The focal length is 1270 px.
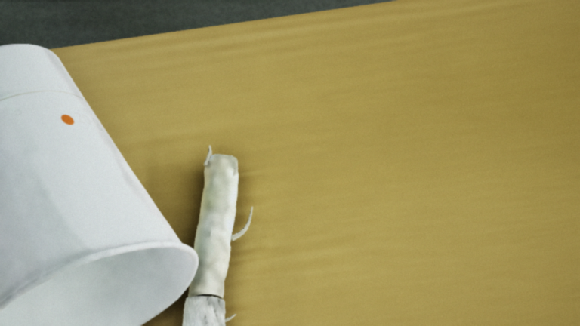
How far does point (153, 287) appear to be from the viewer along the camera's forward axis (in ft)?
1.694

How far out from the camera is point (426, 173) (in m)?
0.558

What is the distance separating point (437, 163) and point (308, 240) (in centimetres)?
6.9

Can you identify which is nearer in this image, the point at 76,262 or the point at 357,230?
the point at 76,262

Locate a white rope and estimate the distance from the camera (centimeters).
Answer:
(224,174), 53.3 centimeters

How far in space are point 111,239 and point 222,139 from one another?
114mm

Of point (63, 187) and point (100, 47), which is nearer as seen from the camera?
point (63, 187)

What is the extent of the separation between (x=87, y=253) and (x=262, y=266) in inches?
4.24

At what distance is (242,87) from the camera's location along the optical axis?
568mm

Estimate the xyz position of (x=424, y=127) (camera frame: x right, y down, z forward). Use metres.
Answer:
(0.060, -0.016, 0.567)

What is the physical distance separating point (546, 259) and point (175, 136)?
0.170 m

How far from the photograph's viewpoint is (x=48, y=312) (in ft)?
1.698

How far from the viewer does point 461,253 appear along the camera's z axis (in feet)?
1.785

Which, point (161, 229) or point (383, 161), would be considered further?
point (383, 161)

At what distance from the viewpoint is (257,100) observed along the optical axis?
0.566 meters

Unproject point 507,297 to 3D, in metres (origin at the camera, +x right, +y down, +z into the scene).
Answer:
(0.092, 0.057, 0.538)

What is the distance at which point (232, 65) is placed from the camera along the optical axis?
572mm

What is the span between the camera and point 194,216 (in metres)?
0.542
